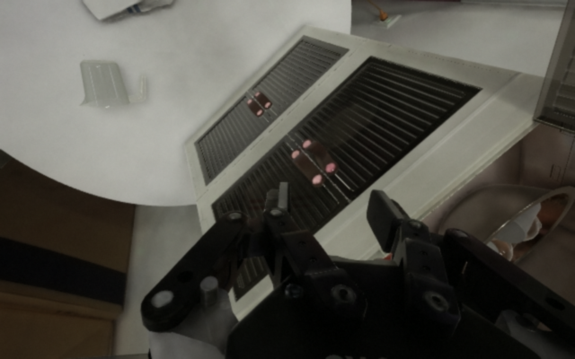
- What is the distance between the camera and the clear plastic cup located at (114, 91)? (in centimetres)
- 53.5 centimeters.
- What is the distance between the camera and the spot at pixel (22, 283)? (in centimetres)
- 78.5 centimeters.
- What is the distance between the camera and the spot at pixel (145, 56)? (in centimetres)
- 57.9 centimeters.
